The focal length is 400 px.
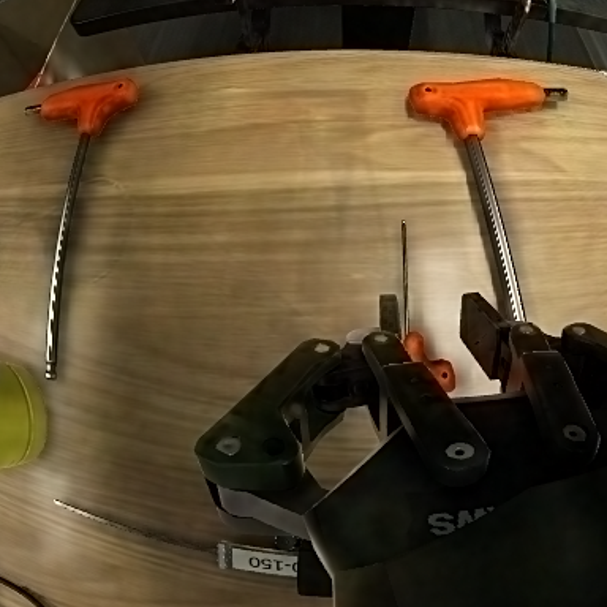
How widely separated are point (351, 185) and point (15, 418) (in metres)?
0.251

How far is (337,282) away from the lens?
0.737 ft

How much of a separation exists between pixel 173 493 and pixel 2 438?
0.340 feet

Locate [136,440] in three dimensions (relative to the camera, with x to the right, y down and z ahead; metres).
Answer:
(-0.100, 0.083, 0.221)

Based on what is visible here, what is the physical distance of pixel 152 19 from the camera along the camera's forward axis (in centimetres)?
27.2

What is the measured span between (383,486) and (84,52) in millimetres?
926

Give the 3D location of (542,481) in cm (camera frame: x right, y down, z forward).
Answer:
(4.5, 3.8, 6.6)

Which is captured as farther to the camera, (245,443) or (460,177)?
(460,177)

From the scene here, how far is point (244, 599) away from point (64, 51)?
0.854m

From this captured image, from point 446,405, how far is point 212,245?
0.604 feet

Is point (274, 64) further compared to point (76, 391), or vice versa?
point (274, 64)

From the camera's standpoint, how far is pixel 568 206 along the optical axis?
0.706ft

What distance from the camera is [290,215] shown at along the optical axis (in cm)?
23.5

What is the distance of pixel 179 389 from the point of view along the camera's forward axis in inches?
8.80

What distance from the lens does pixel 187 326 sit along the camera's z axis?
0.754ft

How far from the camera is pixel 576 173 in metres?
0.218

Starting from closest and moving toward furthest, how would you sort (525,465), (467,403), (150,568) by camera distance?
(525,465) < (467,403) < (150,568)

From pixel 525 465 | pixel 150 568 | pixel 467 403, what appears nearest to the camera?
pixel 525 465

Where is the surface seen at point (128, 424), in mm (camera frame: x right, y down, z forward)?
(-105, 75, 223)

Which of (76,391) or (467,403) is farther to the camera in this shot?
(76,391)

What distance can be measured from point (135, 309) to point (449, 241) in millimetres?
193

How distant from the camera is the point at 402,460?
3.15 inches

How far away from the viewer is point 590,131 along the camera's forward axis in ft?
0.729
